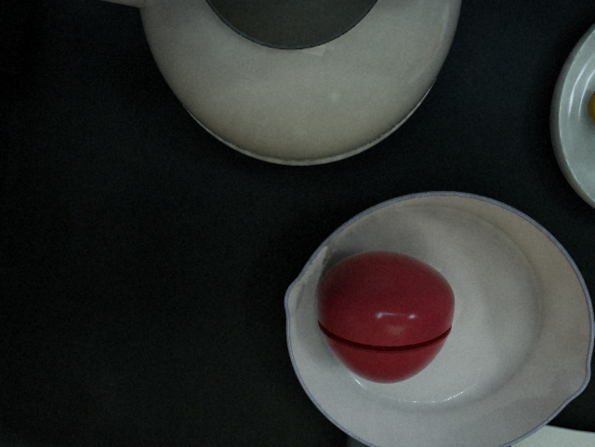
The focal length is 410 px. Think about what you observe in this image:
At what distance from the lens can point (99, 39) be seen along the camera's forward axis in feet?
0.612

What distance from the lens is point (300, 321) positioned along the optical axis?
179mm

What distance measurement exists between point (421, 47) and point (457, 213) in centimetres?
7.5

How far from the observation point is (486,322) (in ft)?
0.625

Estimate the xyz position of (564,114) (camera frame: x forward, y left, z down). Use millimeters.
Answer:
(181, -118, -48)

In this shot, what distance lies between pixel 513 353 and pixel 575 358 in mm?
28

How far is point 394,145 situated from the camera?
7.44 inches

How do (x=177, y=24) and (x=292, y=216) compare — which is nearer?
(x=177, y=24)

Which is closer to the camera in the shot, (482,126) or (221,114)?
(221,114)

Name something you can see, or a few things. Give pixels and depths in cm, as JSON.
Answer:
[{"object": "toy kettle", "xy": [237, 96], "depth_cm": 13.1}, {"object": "toy tomato", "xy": [365, 299], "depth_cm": 14.5}]

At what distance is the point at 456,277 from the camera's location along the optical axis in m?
0.190

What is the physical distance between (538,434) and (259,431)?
0.455ft

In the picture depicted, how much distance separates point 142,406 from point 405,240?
0.159 meters

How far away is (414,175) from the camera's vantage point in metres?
0.191

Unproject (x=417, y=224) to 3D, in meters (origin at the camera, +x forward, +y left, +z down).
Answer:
(0.182, -0.053, 0.001)

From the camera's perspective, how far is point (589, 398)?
0.204 m

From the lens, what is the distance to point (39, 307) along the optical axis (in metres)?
0.208

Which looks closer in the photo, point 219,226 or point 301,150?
point 301,150
